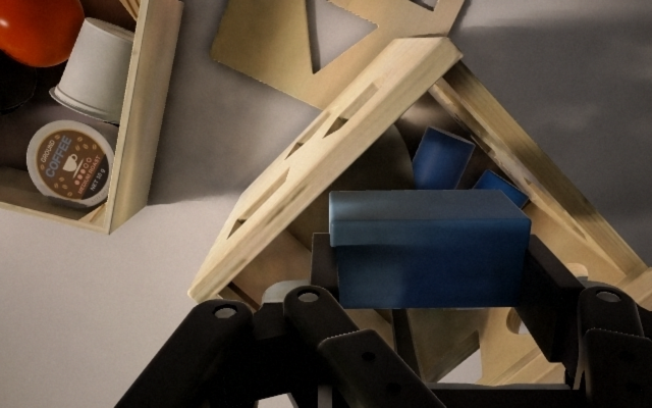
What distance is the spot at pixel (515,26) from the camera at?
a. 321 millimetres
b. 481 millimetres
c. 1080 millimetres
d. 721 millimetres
a. 321 millimetres
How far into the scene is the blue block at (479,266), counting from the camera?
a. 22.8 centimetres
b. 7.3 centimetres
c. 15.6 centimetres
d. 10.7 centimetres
c. 15.6 centimetres
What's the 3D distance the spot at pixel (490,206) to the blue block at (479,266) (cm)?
1.9 centimetres
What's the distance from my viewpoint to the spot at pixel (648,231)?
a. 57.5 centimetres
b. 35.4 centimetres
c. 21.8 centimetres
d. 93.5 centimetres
b. 35.4 centimetres
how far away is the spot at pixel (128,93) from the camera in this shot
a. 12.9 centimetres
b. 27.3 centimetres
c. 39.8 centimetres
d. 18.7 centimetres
b. 27.3 centimetres
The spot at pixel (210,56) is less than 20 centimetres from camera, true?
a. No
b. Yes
a. No
